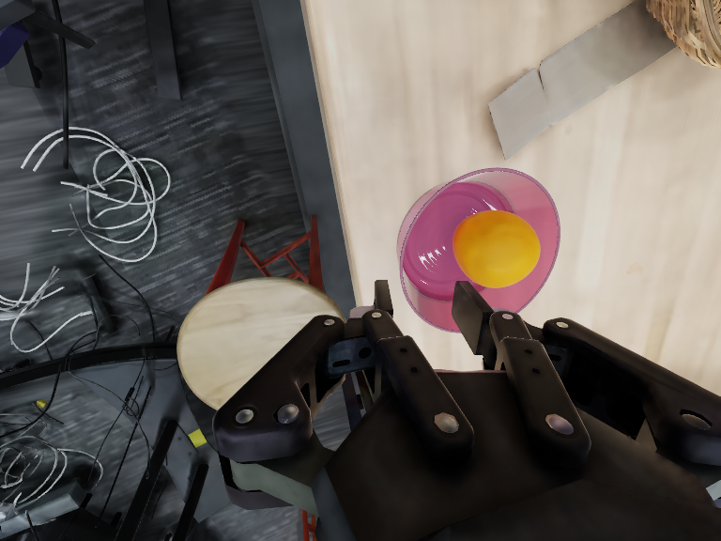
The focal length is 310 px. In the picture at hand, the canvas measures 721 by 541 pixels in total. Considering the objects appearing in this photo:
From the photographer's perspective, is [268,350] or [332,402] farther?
[332,402]

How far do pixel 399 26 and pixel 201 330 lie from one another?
0.564 metres

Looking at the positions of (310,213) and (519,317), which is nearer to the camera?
(519,317)

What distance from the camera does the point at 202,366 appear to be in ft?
1.987

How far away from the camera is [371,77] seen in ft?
0.664

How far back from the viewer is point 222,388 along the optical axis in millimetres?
633

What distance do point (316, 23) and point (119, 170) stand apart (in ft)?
3.757

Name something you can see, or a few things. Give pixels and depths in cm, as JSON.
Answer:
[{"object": "orange fruit", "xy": [482, 255], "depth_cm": 21.2}, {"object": "cardboard strip", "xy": [517, 118], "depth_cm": 22.1}, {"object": "stool", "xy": [236, 326], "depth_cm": 58.4}]

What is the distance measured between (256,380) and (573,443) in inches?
3.03

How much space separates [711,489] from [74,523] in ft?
6.700

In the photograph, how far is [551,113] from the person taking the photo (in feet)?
0.762

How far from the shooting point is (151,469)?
1003 millimetres

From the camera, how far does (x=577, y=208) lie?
0.269 meters

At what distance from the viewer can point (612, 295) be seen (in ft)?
1.035

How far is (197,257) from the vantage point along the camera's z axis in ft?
3.952

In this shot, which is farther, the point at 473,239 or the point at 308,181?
the point at 308,181

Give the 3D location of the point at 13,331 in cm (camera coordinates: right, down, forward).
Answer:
(-132.1, 23.1, 117.7)

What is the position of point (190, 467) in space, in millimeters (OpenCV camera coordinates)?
(-707, 816, 1282)
